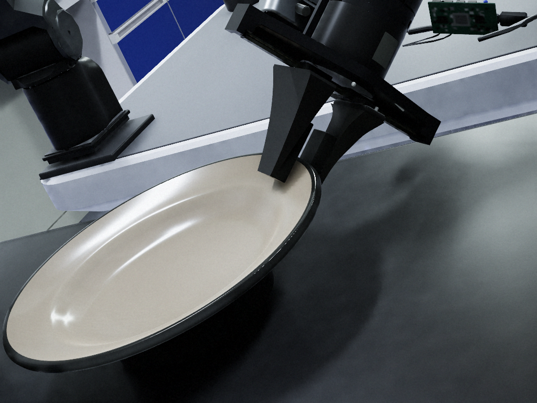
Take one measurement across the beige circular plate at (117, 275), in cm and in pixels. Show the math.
True span ≈ 21.2 cm
Edge pixels: (18, 365), (321, 183)
Span in pixels = √((321 − 18)² + (365 − 183)²) = 353 px
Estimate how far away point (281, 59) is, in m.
0.64
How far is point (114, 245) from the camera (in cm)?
71.0
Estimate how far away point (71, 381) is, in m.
0.65
